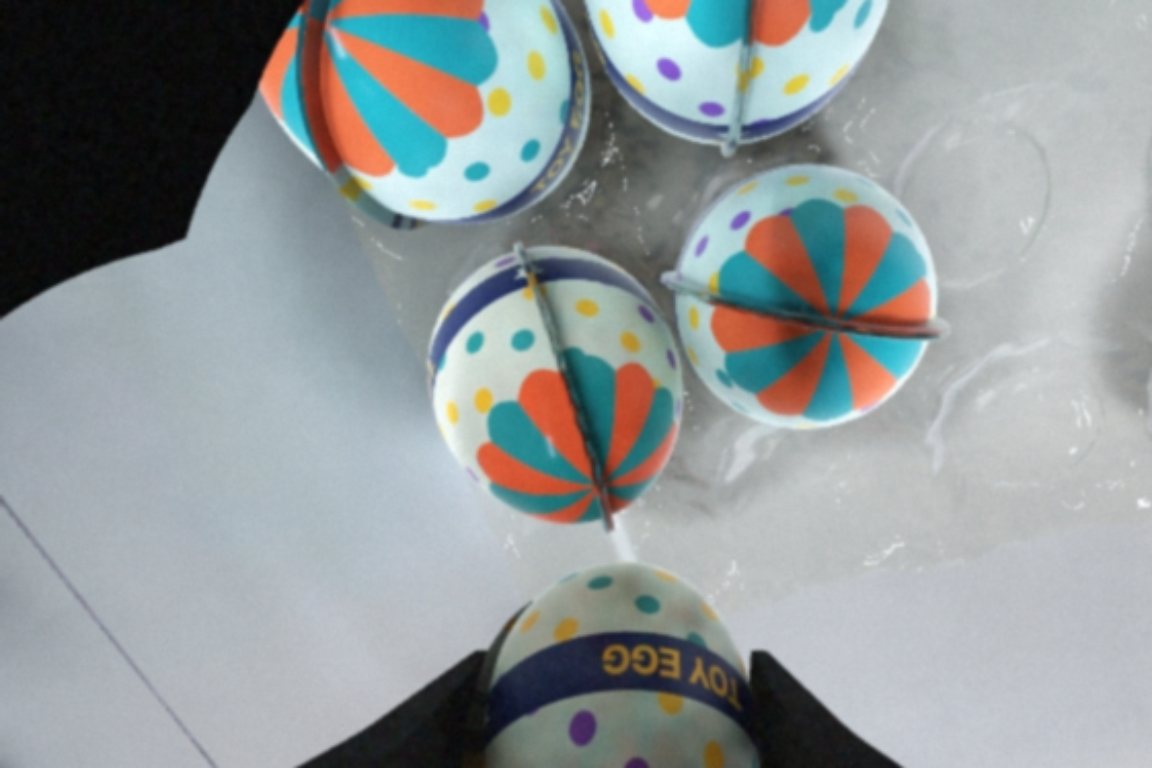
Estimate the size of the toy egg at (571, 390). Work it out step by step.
True size ≈ 4.8 cm
Opposite edges: (437, 323), (675, 442)
Size in the image = √((675 - 437)² + (442 - 323)²) = 266 px
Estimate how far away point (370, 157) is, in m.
0.080
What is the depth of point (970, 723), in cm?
19.8
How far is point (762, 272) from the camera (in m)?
0.084
